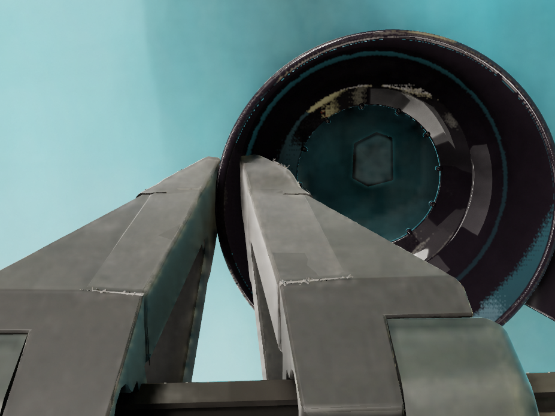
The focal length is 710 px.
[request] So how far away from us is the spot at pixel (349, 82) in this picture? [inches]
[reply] It's about 7.4 inches away.
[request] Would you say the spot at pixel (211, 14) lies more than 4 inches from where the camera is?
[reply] Yes
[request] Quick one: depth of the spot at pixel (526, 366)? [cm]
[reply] Around 23.1 centimetres.
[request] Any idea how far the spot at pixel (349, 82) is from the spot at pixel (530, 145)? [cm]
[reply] I'd say 5.1 centimetres.
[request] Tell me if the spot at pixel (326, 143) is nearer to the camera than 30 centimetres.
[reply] Yes
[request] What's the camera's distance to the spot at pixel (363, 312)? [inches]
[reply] I'd estimate 3.5 inches.
